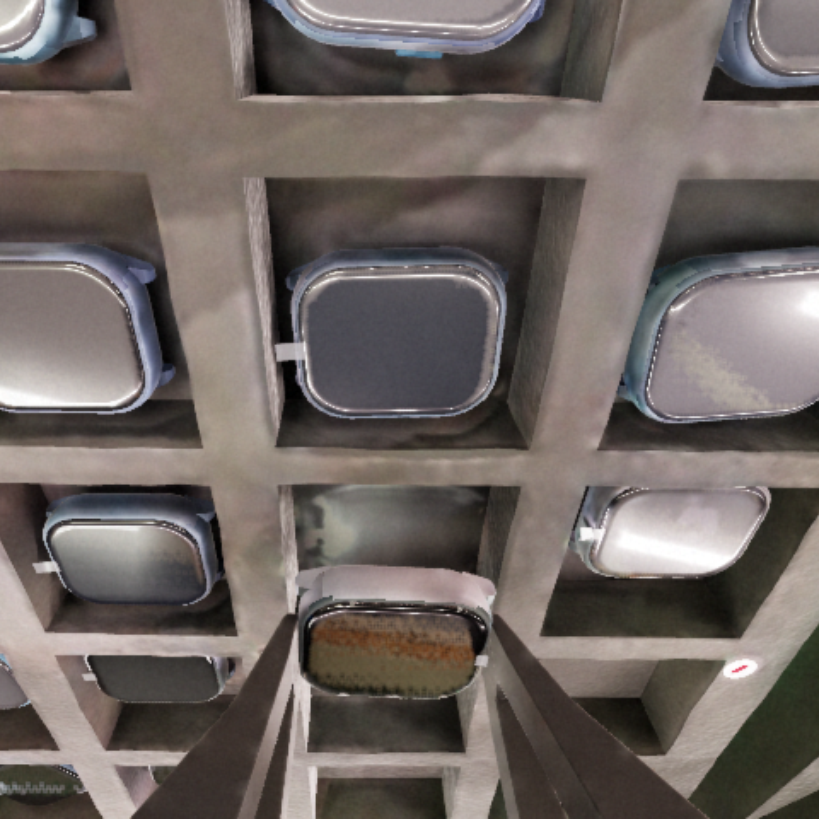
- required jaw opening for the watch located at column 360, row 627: 0.044 metres
